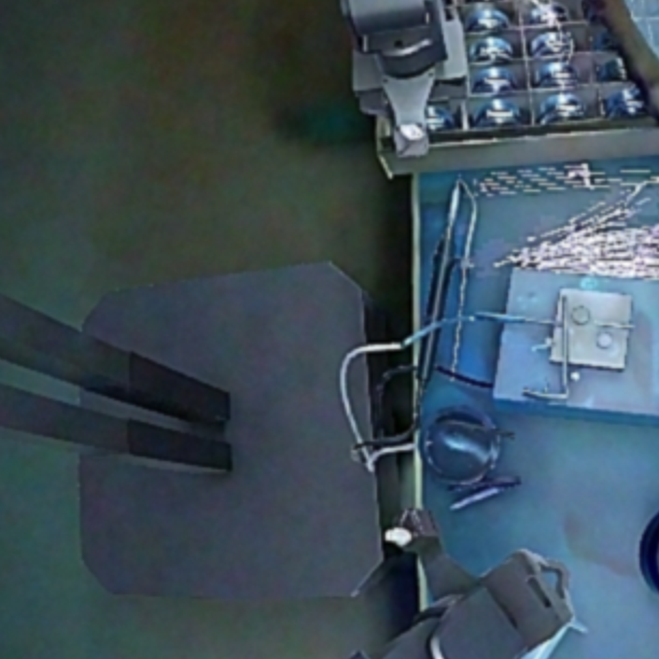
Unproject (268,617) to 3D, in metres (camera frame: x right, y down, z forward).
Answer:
(-0.146, 0.612, 1.419)

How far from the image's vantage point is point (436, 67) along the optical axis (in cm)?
57.6

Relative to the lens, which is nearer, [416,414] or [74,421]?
[416,414]

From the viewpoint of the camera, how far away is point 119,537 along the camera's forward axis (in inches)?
50.50

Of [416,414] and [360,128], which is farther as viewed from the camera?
[360,128]

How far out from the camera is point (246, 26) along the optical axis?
71.80 inches

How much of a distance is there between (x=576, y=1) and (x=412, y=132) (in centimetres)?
32.8

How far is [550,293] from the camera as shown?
59.8 centimetres

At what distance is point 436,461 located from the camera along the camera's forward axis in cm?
66.4

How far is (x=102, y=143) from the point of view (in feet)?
6.080

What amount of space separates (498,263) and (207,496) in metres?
0.781

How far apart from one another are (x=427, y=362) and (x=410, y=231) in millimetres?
903

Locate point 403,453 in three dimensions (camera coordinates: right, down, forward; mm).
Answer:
(148, 255, 1426)

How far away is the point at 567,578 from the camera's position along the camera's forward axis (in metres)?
0.521

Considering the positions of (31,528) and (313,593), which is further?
(31,528)

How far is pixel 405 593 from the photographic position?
53.35 inches

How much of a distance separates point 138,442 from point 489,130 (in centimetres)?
62.7

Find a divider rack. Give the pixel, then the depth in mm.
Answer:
[492, 143], 662 mm
